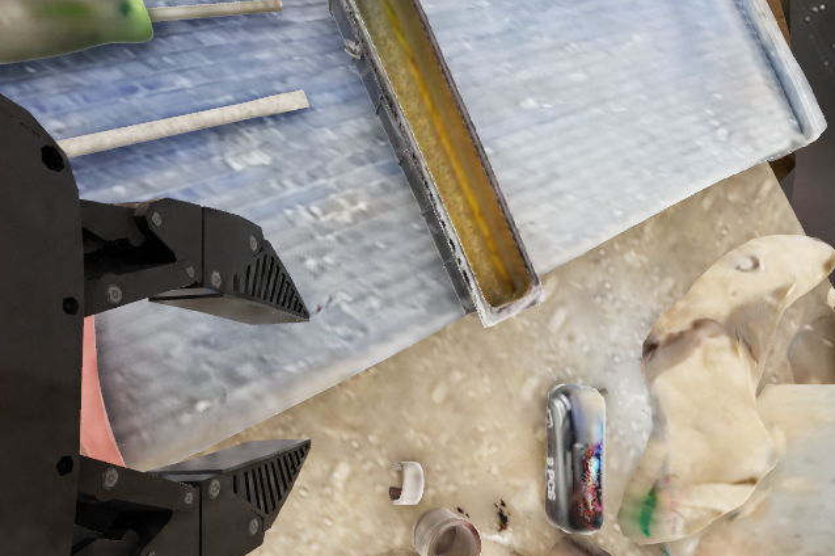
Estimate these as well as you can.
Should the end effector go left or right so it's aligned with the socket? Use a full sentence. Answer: Relative to the gripper, the socket is on the right.
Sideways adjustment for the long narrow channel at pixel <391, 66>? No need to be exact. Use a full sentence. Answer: The lateral offset of the long narrow channel from the gripper fingertips is 4 centimetres right.
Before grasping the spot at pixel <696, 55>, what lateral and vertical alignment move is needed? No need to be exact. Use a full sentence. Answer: The horizontal and vertical correction to target the spot at pixel <696, 55> is 27 centimetres right and 28 centimetres up.
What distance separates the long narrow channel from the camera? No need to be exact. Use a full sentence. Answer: From the lens, the long narrow channel is about 27 centimetres away.
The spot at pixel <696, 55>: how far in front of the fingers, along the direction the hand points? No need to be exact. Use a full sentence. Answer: Along the gripper's pointing direction, the spot at pixel <696, 55> lies ahead of the fingertips by 18 centimetres.
